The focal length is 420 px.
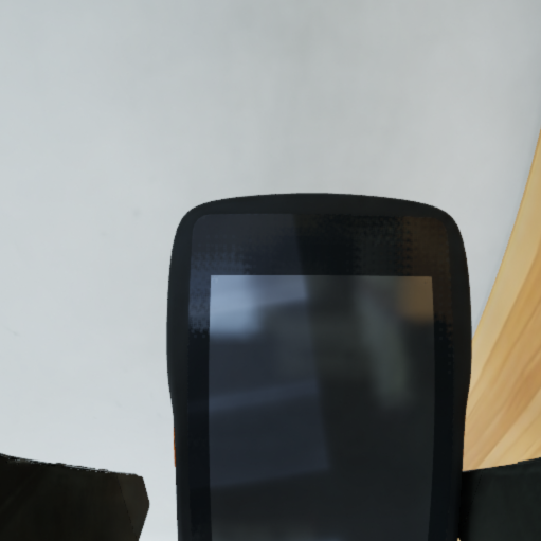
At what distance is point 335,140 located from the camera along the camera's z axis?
266 mm

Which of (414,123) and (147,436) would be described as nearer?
(414,123)

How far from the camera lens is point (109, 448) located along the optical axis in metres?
0.539

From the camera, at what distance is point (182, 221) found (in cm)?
10.1

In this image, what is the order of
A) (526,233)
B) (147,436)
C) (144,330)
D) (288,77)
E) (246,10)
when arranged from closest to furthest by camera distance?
(246,10)
(288,77)
(526,233)
(144,330)
(147,436)

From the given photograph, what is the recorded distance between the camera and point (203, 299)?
0.095 meters

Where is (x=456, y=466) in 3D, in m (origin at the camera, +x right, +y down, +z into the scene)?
(0.044, 0.046, 0.084)

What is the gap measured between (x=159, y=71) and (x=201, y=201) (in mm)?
98

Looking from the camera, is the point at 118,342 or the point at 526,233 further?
the point at 118,342

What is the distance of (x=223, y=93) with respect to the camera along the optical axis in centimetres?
23.9

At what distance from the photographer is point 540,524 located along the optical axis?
0.055m

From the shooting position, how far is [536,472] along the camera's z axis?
60mm

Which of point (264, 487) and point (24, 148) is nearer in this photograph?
point (264, 487)

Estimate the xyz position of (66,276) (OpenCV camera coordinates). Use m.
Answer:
(-0.171, 0.003, 0.321)

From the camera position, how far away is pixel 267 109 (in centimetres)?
24.9

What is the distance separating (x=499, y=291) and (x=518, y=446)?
0.519ft

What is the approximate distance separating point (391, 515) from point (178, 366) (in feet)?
0.200

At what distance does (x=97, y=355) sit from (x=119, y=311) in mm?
74

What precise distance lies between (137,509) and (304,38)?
9.50 inches

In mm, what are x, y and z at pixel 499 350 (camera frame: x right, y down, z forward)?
(233, 79, 375)

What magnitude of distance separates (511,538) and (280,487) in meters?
0.053

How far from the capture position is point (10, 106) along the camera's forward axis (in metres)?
0.221

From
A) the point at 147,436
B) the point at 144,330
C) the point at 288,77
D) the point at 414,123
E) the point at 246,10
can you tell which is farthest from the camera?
the point at 147,436
